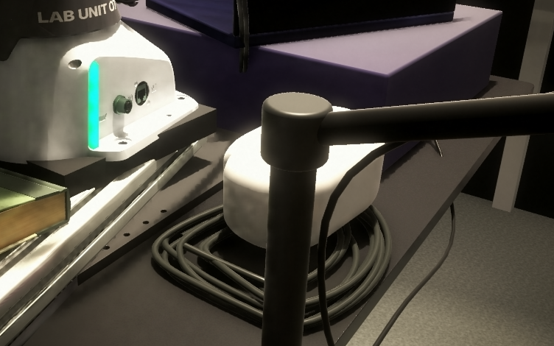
I want to know how far point (23,169) is from the camera.
A: 0.55 metres B: 1.21 metres C: 0.81 metres
A
Find the real distance, not the image one, between the cable coil at pixel (197,280) and point (250,188).
A: 0.05 metres B: 0.08 metres
B
am i right that point (63,334) is further from camera than point (149,167)
A: Yes B: No
B
Let me know the depth of the cable coil at pixel (197,280).
A: 0.29 metres B: 0.17 metres C: 0.10 metres D: 0.51 metres
D
Who's closer to the camera, point (250,188) or point (262,140)?
A: point (262,140) B: point (250,188)
A
